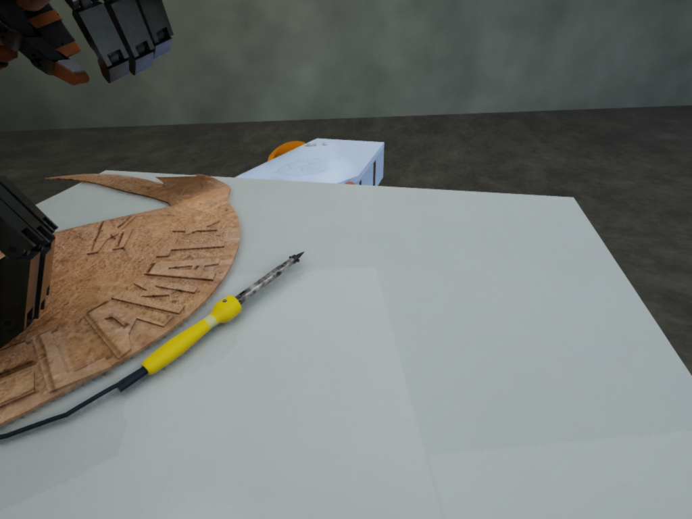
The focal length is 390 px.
Report the point-to-point distance between the brown fish-shaped board at x=103, y=324 and the yellow wood-burning pen at x=224, y=315. In cm, please. 12.5 centimetres
Tell me the distance between the camera and the spot at x=324, y=358. In cm, please. 36.8 centimetres
I'd like to know how much farther the yellow wood-burning pen at x=224, y=315 is than the black cord at x=74, y=409 from where the camera is. In cm, please. 8.4 centimetres
Next, the distance between the black cord at x=74, y=409 and the spot at x=272, y=432. In cm, please. 16.3 centimetres
I need to know if the brown fish-shaped board at x=103, y=324 is closer than 54 centimetres to the camera. Write 1 for yes and 0 for no. 1
For the spot at x=272, y=432 and the spot at x=597, y=331, which is farther from the camera? the spot at x=597, y=331
